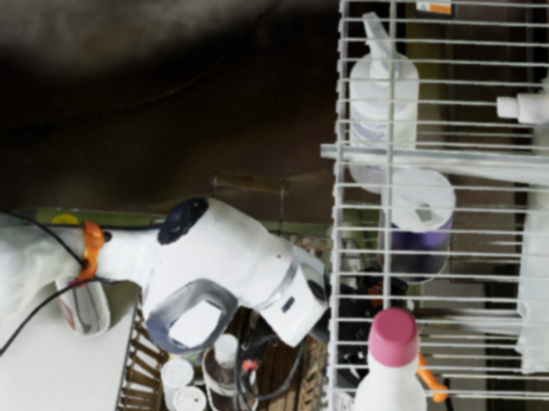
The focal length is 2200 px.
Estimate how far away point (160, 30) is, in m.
4.217
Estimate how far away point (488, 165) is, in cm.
226.9
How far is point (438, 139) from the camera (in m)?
4.076
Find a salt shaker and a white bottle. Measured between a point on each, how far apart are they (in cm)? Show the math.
Salt shaker: pixel (181, 374), depth ≈ 279.7 cm
White bottle: pixel (391, 389), depth ≈ 200.4 cm
Gap across the image ≈ 26.5 cm
Depth gap = 279.7 - 200.4 = 79.3 cm
Straight-line distance = sqrt(gap across the image^2 + depth gap^2) = sqrt(26.5^2 + 79.3^2) = 83.6 cm
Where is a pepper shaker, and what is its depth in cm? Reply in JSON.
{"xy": [192, 405], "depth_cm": 277.7}
